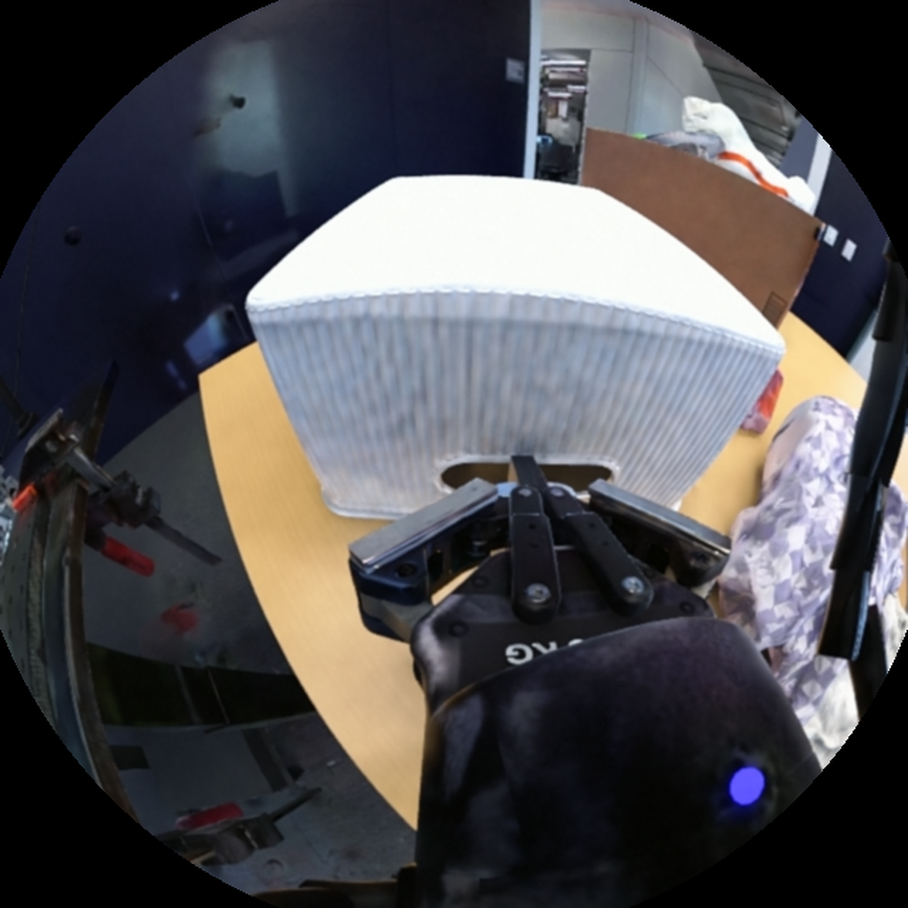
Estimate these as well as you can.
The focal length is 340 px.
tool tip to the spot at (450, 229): 15 centimetres
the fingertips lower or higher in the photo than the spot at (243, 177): lower
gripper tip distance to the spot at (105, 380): 39 centimetres
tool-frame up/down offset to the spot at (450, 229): up 14 centimetres
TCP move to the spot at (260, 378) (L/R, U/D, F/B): left 26 centimetres, up 3 centimetres, forward 18 centimetres
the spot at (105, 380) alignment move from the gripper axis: left 38 centimetres, up 7 centimetres
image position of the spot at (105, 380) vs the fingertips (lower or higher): higher
